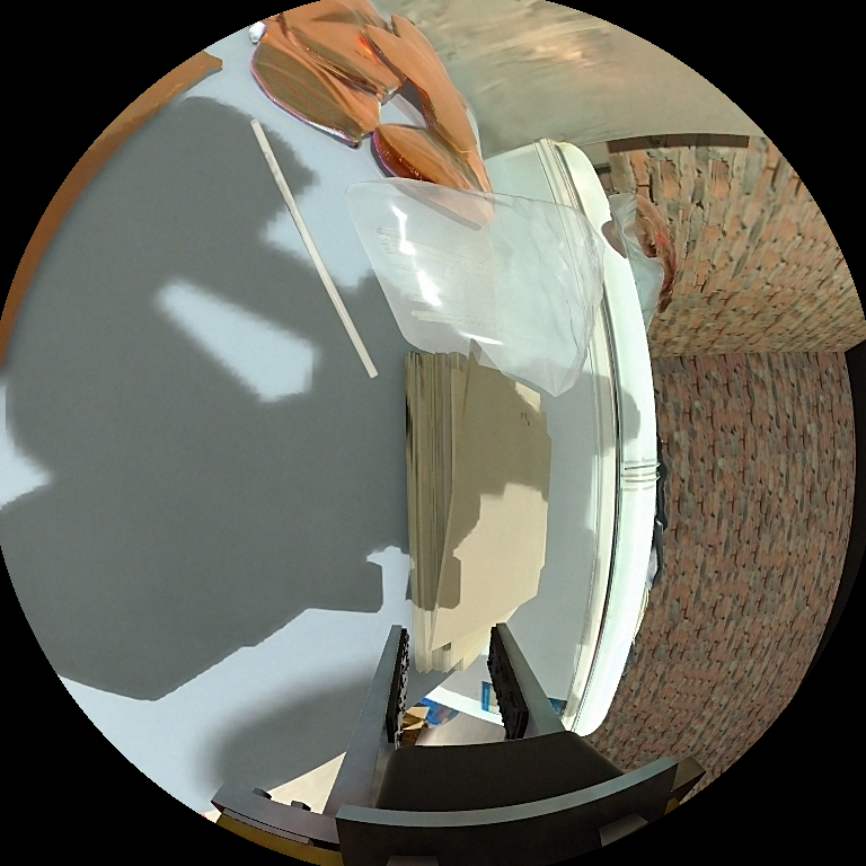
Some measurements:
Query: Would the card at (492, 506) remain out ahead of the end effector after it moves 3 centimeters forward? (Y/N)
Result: Y
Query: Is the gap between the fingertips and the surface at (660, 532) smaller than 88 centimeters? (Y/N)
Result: Y
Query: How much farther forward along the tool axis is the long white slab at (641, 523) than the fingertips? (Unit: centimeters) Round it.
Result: 20
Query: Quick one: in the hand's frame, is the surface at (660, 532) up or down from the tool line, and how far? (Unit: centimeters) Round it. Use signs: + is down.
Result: 4
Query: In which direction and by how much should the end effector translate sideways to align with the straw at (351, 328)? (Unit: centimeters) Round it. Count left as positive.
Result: 4
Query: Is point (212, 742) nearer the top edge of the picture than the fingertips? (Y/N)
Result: N
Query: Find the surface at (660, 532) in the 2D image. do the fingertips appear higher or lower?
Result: lower
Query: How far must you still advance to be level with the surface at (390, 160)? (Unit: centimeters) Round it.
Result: 2
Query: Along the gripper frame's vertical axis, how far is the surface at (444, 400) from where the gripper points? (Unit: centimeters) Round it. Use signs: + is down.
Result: -11
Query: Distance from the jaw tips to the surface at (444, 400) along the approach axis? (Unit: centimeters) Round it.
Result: 5
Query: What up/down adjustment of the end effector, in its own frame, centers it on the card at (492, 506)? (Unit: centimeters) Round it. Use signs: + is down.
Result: -5
